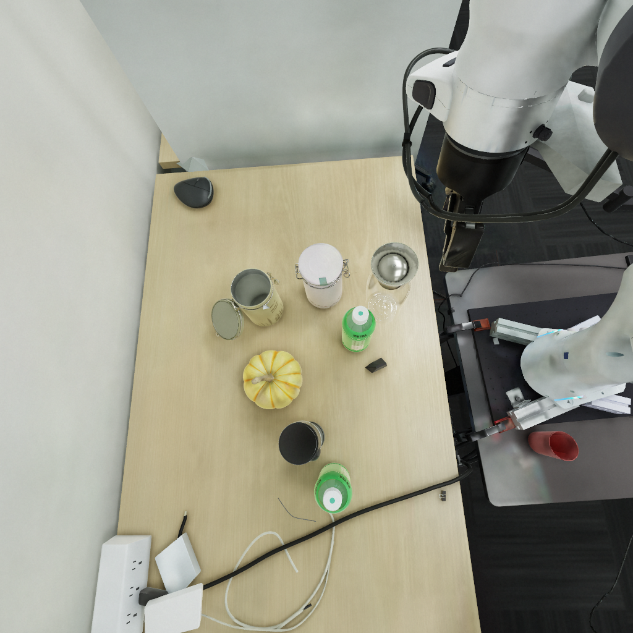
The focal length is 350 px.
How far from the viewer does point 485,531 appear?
4.608 feet

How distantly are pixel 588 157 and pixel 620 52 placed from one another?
12.7 centimetres

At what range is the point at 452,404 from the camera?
5.076 feet

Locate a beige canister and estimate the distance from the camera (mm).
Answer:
(255, 282), 808 mm

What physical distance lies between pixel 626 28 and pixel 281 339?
29.09 inches

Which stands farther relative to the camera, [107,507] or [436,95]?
[107,507]

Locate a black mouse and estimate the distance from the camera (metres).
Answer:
(187,190), 0.949 metres

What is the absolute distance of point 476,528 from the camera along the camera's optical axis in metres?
1.410

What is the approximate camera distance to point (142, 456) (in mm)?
795

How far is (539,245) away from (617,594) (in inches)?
56.88

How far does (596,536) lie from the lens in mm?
1375

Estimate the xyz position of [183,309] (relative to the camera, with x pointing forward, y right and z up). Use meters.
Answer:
(0.889, -0.336, 0.018)

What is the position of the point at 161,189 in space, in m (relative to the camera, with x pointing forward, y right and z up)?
(0.995, -0.438, 0.358)

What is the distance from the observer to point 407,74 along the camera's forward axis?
38.0 cm

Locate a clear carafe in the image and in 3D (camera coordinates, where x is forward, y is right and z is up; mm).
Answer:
(384, 308), at (721, 138, 16)

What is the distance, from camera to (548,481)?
31.80 inches

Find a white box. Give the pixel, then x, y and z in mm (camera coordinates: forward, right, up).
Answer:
[179, 575], at (703, -273, -516)

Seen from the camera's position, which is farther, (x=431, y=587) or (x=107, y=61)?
(x=107, y=61)

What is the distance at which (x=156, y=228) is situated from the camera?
960 millimetres

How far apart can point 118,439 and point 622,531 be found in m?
1.830

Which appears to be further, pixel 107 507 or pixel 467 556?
pixel 107 507
